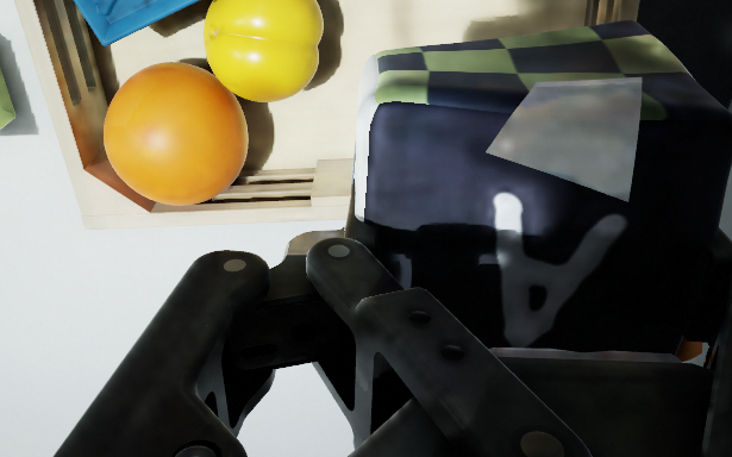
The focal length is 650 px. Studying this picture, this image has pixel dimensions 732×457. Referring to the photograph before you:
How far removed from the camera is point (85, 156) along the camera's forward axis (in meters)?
0.336

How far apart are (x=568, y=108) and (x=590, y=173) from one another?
1.6cm

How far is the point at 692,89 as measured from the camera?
0.133m

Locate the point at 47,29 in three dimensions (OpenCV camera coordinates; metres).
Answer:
(-0.148, -0.093, 0.302)

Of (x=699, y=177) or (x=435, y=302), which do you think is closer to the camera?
(x=435, y=302)

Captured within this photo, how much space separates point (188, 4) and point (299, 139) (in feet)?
0.358

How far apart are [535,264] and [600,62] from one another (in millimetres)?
55

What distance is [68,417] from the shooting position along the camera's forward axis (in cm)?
50.2

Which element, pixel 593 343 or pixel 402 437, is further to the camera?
pixel 593 343

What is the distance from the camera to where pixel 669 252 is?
132 mm

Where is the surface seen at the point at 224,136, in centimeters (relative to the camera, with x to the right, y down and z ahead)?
(-7.0, -4.5, 32.0)

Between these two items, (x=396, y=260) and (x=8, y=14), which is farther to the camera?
(x=8, y=14)

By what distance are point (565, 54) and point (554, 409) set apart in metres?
0.106

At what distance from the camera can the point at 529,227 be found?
0.433 feet

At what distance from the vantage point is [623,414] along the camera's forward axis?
0.285ft

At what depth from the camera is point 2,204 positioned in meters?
0.406

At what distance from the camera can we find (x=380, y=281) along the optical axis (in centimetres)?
11.1
